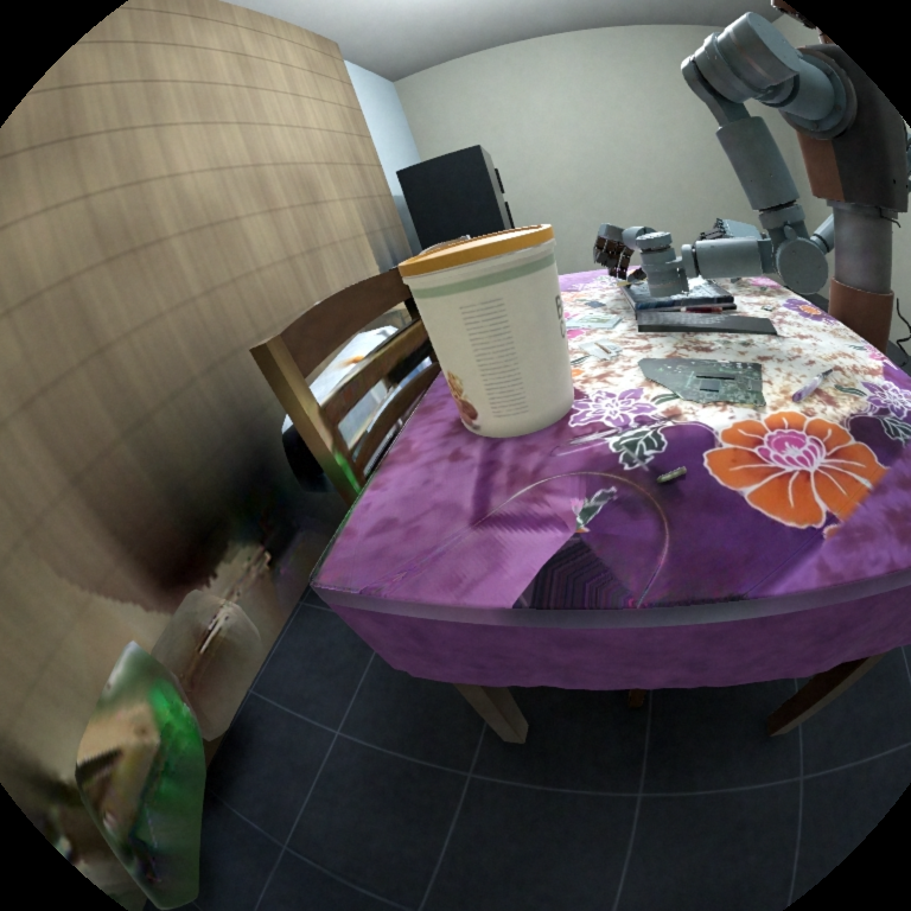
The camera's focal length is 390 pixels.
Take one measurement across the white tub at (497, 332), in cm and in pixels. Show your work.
Real span ≈ 15.0 cm
Edge pixels: (435, 352), (564, 319)
Span in the image = √((564 - 435)² + (352 - 319)²) = 133 px
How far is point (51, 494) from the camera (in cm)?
57.5
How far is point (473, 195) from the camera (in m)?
2.135
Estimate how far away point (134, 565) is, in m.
0.785
